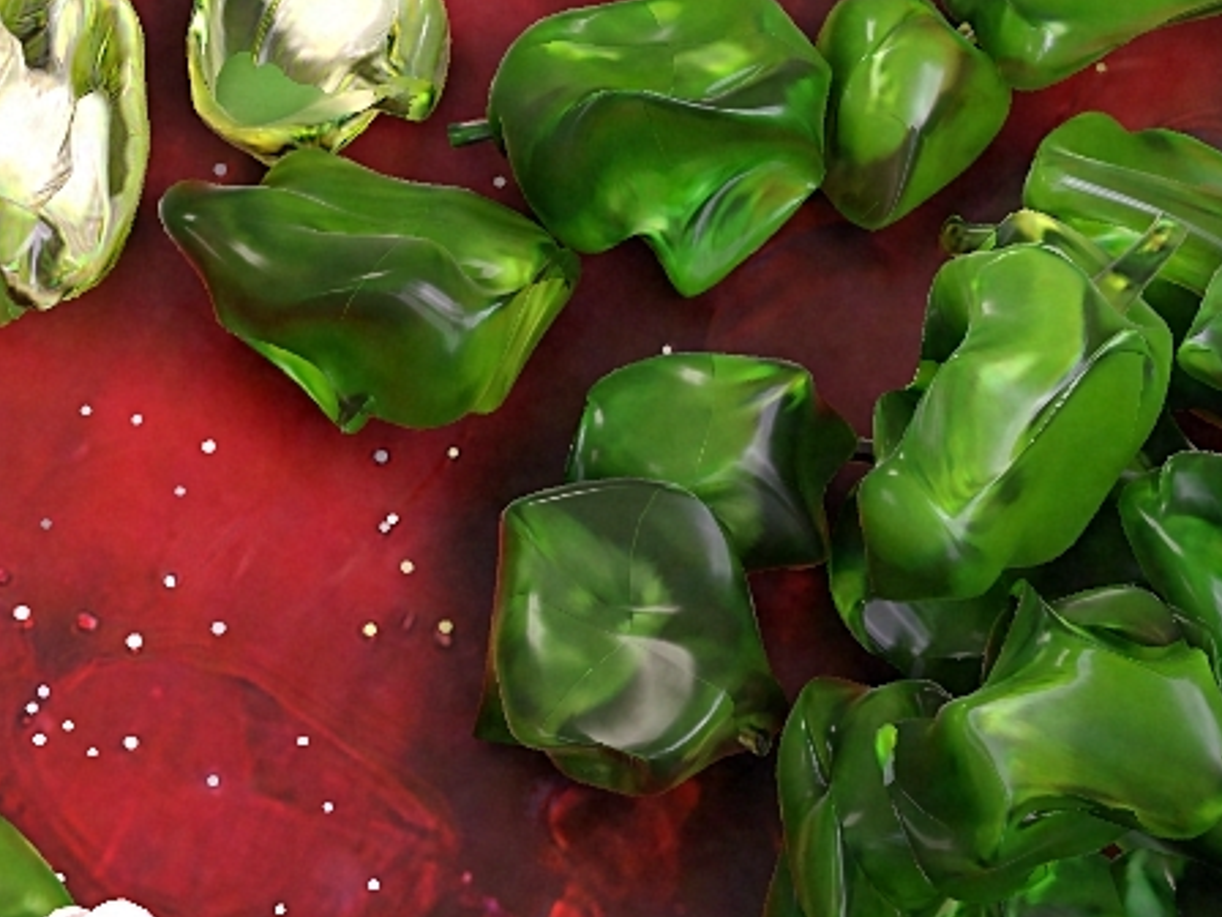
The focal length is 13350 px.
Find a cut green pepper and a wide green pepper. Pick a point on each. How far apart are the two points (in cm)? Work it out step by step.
Cut green pepper: at (36, 107), depth: about 390.1 cm
Wide green pepper: at (645, 148), depth: about 386.6 cm
Offset in the image plane: about 18.0 cm
Depth offset = 390.1 - 386.6 = 3.5 cm
Total distance = sqrt(offset in the image plane^2 + depth offset^2) = sqrt(18.0^2 + 3.5^2) = 18.3 cm
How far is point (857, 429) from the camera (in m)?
3.89
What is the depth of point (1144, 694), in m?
3.71
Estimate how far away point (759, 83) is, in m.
3.87
